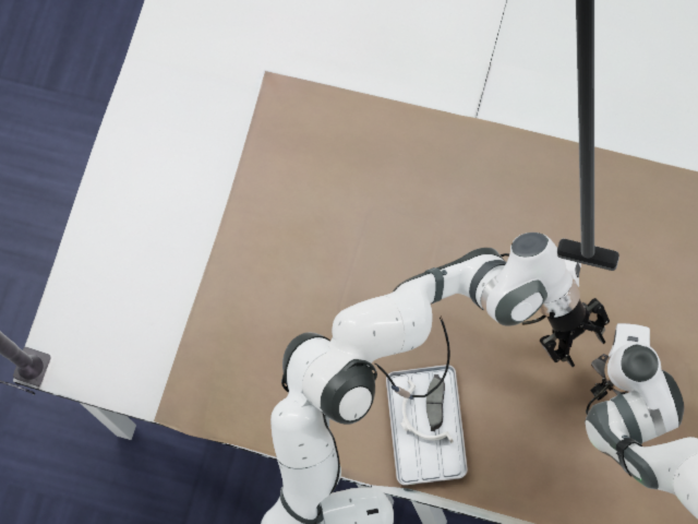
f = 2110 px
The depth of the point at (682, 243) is 436 centimeters.
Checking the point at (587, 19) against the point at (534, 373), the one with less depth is the point at (587, 19).
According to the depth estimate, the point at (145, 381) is 441 centimeters from the camera.
